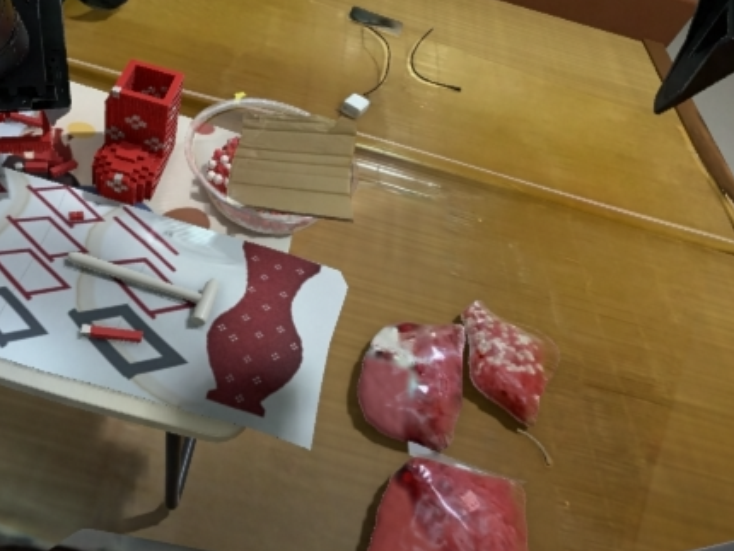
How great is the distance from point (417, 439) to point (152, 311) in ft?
1.560

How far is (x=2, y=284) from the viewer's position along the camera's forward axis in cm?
47.6

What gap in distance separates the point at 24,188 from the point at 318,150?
0.298m

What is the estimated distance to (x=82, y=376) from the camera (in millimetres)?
459

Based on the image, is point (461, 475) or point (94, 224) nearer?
point (94, 224)

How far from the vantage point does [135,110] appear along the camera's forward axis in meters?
0.537

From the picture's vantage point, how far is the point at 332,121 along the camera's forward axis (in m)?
0.661

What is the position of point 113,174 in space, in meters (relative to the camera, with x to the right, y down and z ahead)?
(-0.245, -0.097, 0.543)

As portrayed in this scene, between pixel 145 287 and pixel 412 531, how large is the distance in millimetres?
457

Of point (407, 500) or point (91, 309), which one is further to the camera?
point (407, 500)

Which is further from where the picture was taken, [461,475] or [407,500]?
[461,475]

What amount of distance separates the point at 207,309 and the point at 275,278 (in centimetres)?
8.4

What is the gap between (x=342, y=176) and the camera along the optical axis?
0.614 meters

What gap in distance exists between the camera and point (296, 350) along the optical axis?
54.5cm

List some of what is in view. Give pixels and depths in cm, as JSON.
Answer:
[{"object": "clear plastic bowl", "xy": [272, 224], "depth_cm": 57.8}]

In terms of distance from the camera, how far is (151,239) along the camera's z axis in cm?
55.4

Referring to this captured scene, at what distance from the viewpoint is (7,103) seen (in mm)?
409

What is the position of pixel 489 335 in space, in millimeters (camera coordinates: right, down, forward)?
(180, 87, 1008)
